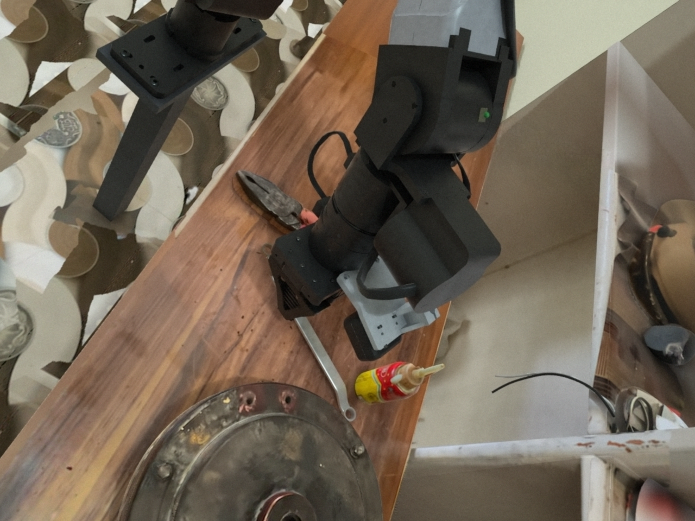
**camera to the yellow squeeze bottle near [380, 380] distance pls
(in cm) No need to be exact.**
51 centimetres

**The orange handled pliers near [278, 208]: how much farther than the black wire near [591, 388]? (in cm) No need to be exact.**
15 centimetres

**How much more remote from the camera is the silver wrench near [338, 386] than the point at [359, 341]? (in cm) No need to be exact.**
10 centimetres

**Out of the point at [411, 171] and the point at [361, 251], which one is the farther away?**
the point at [361, 251]

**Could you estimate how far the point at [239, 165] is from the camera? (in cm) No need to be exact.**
56 centimetres

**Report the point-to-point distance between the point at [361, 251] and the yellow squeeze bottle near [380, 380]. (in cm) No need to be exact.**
17 centimetres

